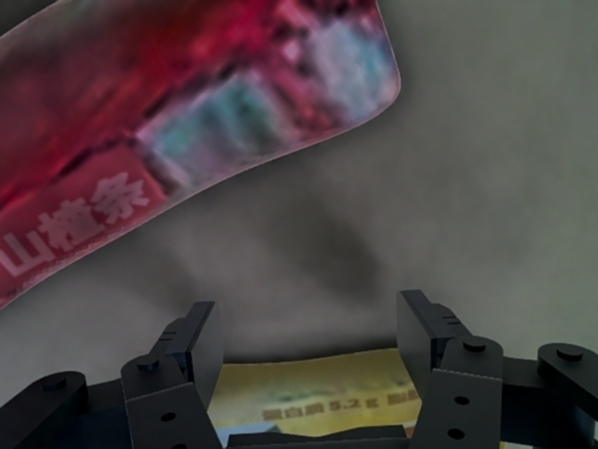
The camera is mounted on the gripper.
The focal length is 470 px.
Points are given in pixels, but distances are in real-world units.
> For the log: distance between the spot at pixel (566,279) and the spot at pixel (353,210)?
8.0 cm
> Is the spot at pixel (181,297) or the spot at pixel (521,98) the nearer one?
the spot at pixel (521,98)
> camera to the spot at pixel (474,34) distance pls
13.4 cm
